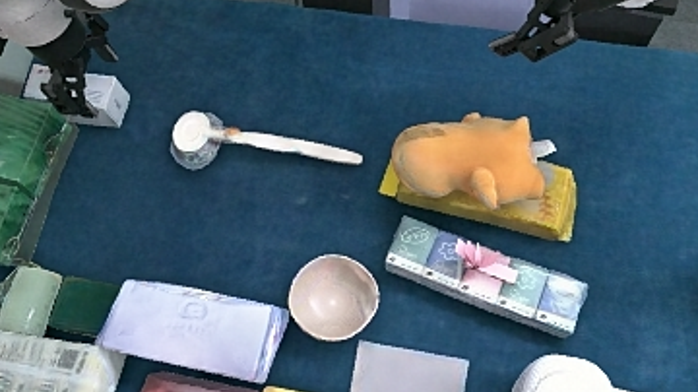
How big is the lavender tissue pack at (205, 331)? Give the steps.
Actual size ≈ 22.1 cm
Opposite edges: (112, 310), (277, 347)
Size in the image = √((277 − 112)² + (347 − 310)²) = 169 px
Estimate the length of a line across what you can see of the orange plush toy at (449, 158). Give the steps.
Actual size ≈ 19.7 cm
Opposite edges: (391, 154), (536, 166)
Size in the image = √((536 − 391)² + (166 − 154)²) = 145 px
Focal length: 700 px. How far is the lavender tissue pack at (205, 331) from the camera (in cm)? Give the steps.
Depth = focal length × actual size / size in the image = 700 × 22.1 / 169 = 91.5 cm
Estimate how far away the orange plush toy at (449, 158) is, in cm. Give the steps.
Depth = focal length × actual size / size in the image = 700 × 19.7 / 145 = 95.1 cm
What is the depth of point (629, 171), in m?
1.072
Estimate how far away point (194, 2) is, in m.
1.182
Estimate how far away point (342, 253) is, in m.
1.033
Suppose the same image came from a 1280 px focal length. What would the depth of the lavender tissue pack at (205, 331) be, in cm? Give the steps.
Depth = focal length × actual size / size in the image = 1280 × 22.1 / 169 = 167.4 cm
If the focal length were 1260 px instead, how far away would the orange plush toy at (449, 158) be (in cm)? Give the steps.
Depth = focal length × actual size / size in the image = 1260 × 19.7 / 145 = 171.2 cm
